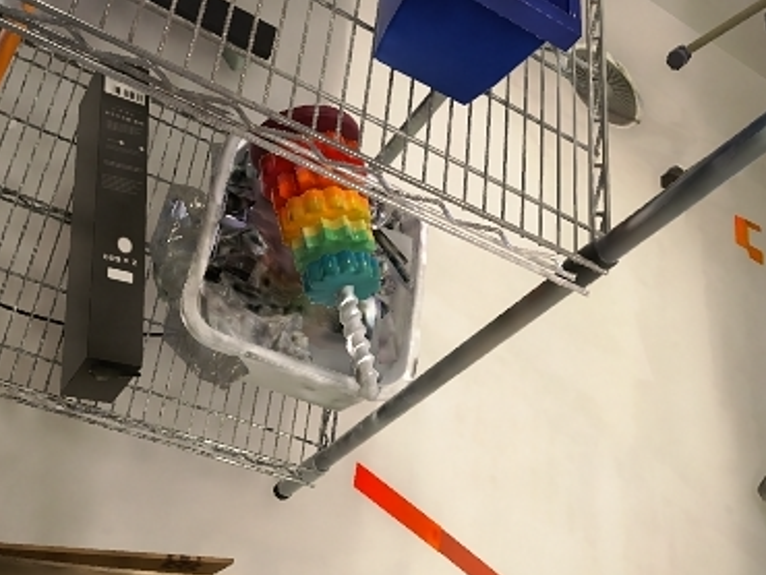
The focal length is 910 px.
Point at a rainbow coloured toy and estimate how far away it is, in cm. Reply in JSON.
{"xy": [350, 315], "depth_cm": 115.0}
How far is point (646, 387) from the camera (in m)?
1.939
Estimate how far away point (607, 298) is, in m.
1.979
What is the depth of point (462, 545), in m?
1.524
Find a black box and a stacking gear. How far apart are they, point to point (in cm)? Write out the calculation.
Black box: pixel (96, 340), depth ≈ 103.3 cm
Stacking gear: pixel (330, 265), depth ≈ 113.2 cm
Offset in the image plane ≈ 27.1 cm
Depth offset = 113.2 − 103.3 = 9.9 cm
Total distance = √(offset in the image plane² + depth offset²) = √(27.1² + 9.9²) = 28.9 cm
